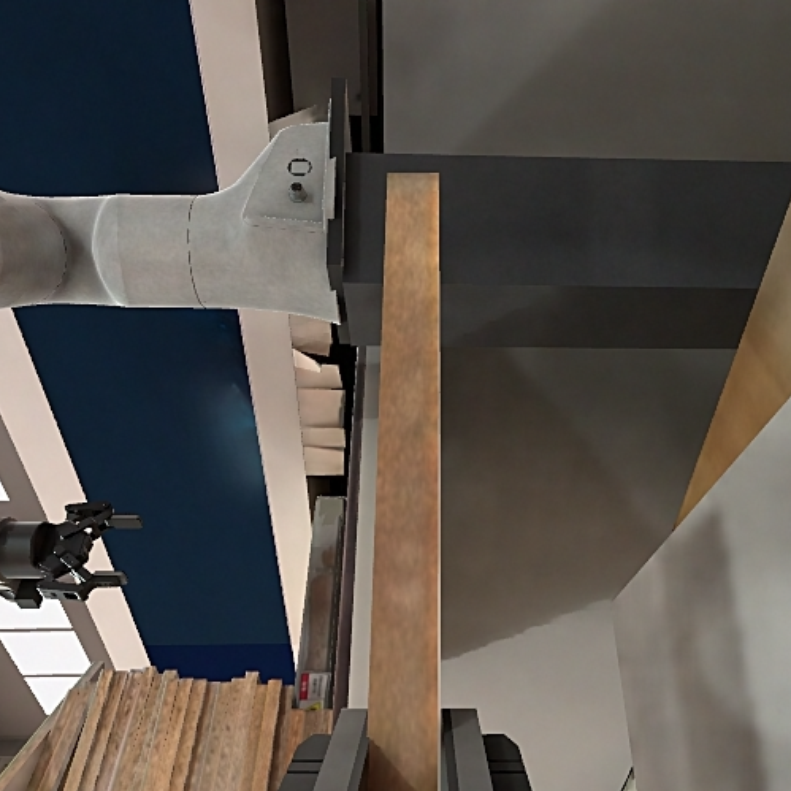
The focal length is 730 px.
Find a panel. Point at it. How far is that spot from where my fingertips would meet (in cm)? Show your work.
Where the fingertips would meet: at (408, 774), depth ~ 13.6 cm
Panel: at (397, 785), depth ~ 12.3 cm
Ahead = object depth - fingertip depth = 12.3 - 13.6 = -1.3 cm
Right of the fingertips ~ -0.2 cm
Down from the fingertips ~ -0.3 cm
Straight-line distance = sqrt(ahead**2 + right**2 + down**2) = sqrt((-1.3)**2 + (-0.2)**2 + (-0.3)**2) = 1.3 cm
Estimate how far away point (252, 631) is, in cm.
194.1
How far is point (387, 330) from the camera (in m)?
0.159
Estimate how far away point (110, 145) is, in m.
1.108
